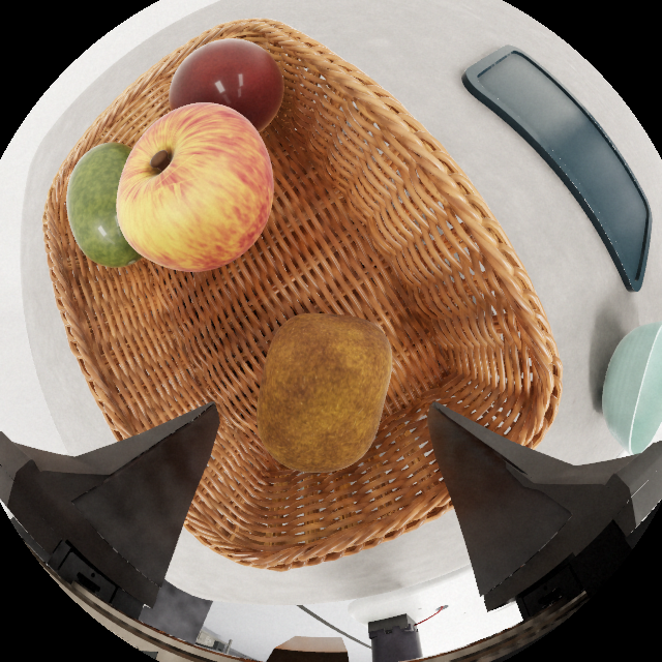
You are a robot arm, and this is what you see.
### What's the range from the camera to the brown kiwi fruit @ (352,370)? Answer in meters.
0.084 m

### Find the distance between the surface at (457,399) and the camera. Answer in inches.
4.6 in

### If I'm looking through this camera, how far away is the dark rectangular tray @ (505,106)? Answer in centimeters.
11.3 cm

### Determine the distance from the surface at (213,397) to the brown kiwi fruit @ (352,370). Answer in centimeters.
10.0 cm

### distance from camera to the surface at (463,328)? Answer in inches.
4.3 in

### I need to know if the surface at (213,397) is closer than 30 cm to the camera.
yes

